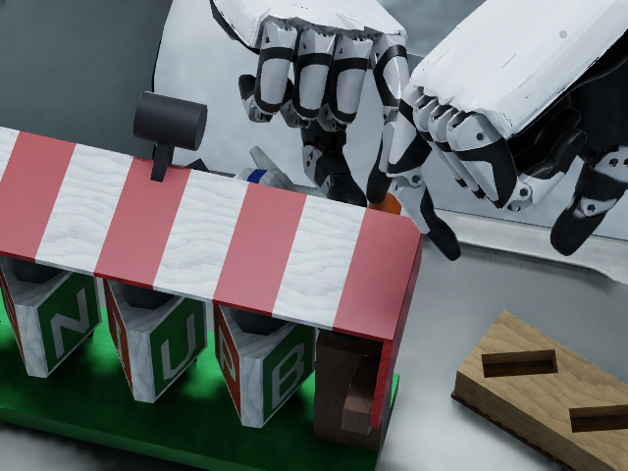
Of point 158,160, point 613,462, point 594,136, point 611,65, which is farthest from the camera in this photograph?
point 613,462

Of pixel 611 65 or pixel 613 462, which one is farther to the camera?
pixel 613 462

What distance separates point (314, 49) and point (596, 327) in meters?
0.241

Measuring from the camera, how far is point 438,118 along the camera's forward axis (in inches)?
38.65

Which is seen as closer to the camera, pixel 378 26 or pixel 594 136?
pixel 594 136

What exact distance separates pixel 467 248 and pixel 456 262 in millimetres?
11

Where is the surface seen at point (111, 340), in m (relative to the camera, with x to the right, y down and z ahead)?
(-0.105, 0.054, 1.239)

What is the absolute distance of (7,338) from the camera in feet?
4.064

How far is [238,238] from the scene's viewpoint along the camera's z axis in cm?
109.6

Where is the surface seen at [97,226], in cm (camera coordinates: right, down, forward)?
(-10.0, -0.4, 109.8)

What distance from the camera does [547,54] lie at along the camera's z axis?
3.159ft

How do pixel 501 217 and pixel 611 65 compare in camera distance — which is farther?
pixel 501 217

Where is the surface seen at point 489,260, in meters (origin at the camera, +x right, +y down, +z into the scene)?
(0.094, 0.013, 1.285)

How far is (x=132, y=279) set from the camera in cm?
108.4

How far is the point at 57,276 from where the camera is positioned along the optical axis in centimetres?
114.7

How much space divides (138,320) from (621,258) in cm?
29.3

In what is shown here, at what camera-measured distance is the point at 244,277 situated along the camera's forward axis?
108.5 centimetres

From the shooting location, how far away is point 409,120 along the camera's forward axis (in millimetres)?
1020

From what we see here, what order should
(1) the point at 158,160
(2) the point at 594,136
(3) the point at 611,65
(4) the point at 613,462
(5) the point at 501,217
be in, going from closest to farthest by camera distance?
(3) the point at 611,65 < (2) the point at 594,136 < (1) the point at 158,160 < (4) the point at 613,462 < (5) the point at 501,217

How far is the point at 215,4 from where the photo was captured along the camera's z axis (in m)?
1.195

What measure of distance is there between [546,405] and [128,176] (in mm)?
252

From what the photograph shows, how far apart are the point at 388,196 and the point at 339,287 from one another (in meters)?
0.104

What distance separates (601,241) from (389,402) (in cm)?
17.0
